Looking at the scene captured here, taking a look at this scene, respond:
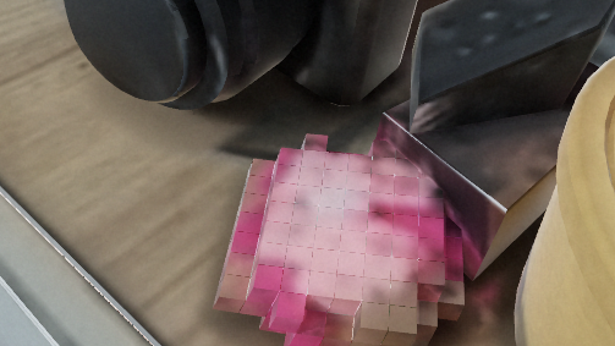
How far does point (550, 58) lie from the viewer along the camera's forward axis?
15.0 cm

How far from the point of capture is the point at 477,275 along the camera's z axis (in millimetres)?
160

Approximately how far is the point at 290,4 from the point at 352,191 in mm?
49

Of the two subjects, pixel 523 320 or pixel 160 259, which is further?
pixel 160 259

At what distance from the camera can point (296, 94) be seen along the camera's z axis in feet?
0.67

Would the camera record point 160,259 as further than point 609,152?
Yes

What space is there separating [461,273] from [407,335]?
0.02 meters

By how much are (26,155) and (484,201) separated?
11.9cm

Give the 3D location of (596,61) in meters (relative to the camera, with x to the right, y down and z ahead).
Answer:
(0.097, -0.038, 0.228)

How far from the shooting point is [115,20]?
0.17m

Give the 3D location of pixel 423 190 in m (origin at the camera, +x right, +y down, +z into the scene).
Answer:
(0.027, 0.004, 0.156)

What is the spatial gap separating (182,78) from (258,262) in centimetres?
4.9

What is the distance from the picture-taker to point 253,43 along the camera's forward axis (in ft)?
0.53

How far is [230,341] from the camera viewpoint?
0.475ft

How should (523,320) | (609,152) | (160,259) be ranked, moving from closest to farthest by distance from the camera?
1. (609,152)
2. (523,320)
3. (160,259)

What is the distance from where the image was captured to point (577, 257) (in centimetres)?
9.5

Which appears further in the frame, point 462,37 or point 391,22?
point 391,22

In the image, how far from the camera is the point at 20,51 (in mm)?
212

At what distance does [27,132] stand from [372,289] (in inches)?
4.28

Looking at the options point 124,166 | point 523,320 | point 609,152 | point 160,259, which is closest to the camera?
point 609,152

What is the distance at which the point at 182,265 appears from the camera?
0.16 m

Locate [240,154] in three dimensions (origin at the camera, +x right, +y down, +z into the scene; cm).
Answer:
(-1.9, -0.5, 18.5)
